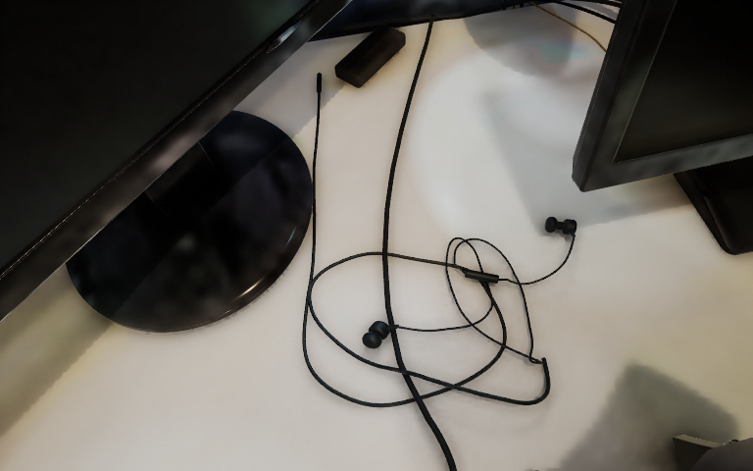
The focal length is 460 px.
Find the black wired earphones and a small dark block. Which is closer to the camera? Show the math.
Black wired earphones: at (403, 371), depth ≈ 31.1 cm
Small dark block: at (394, 40), depth ≈ 46.6 cm
Compare the depths: 31.1 < 46.6
Closer to the camera: black wired earphones
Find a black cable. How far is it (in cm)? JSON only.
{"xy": [385, 223], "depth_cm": 37.1}
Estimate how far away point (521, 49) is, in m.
0.47
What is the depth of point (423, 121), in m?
0.43
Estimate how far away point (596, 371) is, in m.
0.31
